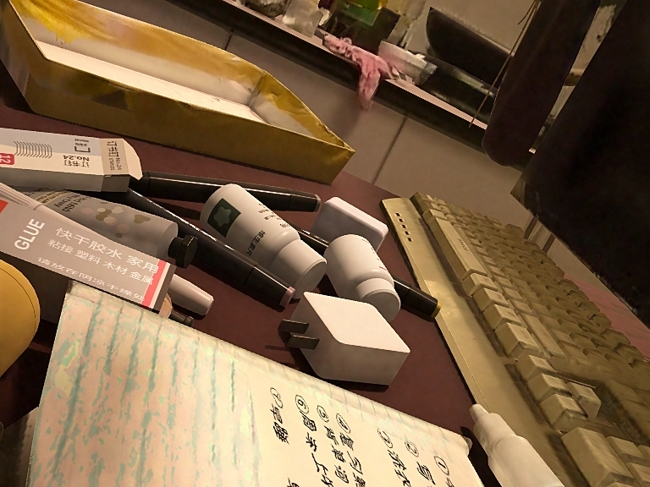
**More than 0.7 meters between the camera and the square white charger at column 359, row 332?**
No.

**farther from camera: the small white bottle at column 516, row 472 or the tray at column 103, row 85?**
tray

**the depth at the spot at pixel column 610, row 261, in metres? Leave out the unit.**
0.54

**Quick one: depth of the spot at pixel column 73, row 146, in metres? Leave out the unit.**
0.37

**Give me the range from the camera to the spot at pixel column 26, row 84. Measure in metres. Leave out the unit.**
0.48

